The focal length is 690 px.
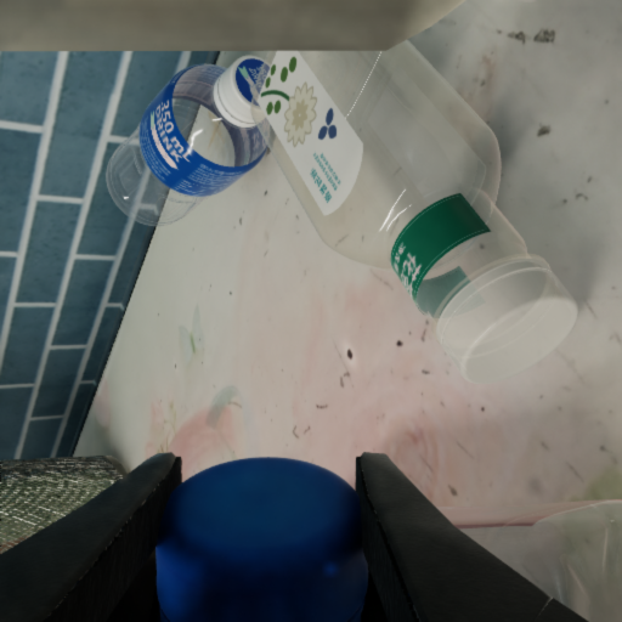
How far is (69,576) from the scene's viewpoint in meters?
0.063

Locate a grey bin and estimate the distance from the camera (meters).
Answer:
(52, 464), 0.592 meters

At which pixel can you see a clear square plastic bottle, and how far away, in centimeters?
(402, 122), 22.0 centimeters

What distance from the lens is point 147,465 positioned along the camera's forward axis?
100mm

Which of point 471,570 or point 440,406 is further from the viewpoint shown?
point 440,406

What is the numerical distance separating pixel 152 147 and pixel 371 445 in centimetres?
19.9

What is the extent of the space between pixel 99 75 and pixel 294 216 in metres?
0.203

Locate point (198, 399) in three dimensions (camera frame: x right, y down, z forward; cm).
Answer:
(-7.8, 6.1, 47.9)

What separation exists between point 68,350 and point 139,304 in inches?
5.81

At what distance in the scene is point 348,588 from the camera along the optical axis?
0.294 feet

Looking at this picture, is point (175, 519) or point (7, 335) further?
point (7, 335)

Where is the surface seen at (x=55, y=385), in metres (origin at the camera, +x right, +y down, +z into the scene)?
(-0.268, 0.078, 0.721)

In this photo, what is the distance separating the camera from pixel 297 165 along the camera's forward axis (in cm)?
25.9

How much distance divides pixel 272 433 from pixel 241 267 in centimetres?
10.4

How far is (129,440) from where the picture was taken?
0.603 m

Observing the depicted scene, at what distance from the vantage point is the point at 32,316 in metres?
0.630

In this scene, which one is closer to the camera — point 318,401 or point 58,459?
point 318,401

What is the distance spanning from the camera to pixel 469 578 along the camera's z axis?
63mm

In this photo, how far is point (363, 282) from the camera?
321 mm
